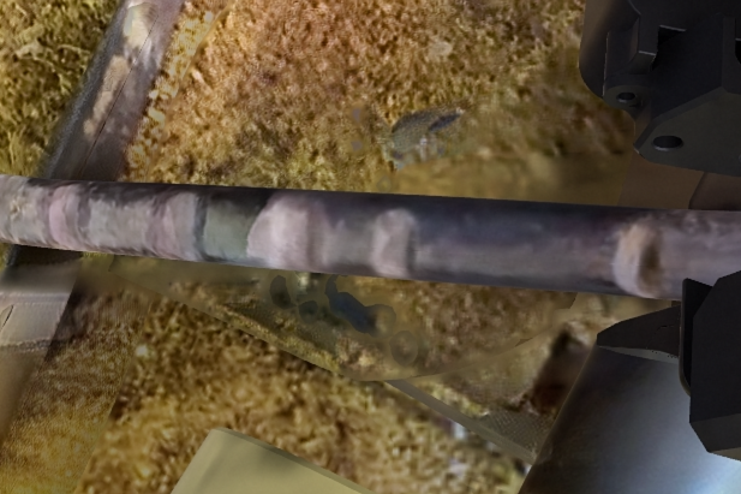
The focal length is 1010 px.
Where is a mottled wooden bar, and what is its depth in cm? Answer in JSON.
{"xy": [101, 221], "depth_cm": 48.8}
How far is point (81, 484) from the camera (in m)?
0.898
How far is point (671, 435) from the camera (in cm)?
35.1
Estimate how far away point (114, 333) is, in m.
0.592
